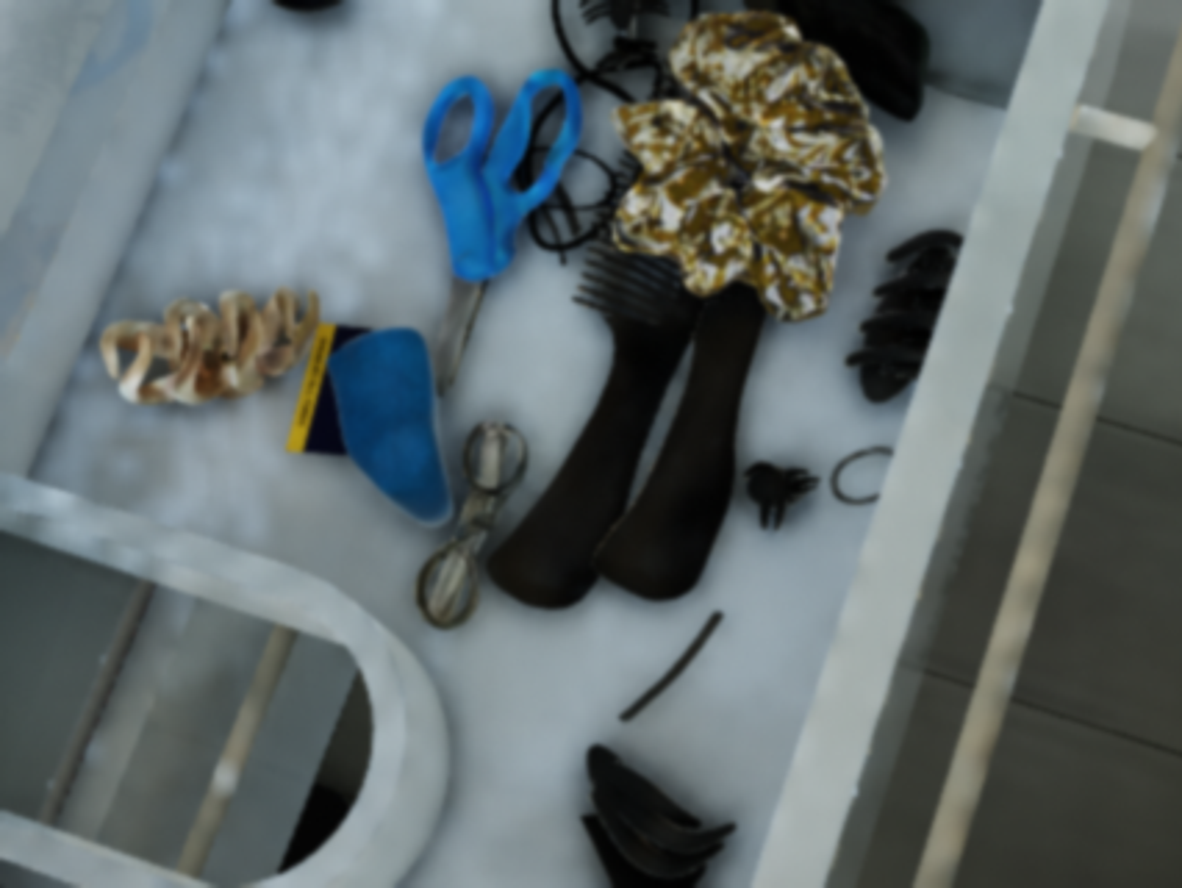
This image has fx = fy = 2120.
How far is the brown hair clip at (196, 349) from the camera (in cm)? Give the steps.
Physical size ≈ 7.6 cm
Edge pixels: (105, 361), (312, 335)
Size in pixels = √((312 - 105)² + (361 - 335)²) = 209 px
Depth = focal length × physical size / size in pixels = 2120 × 7.6 / 209 = 77.1 cm
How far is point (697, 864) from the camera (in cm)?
72.1
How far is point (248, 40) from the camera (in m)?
0.837
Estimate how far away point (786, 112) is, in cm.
74.3
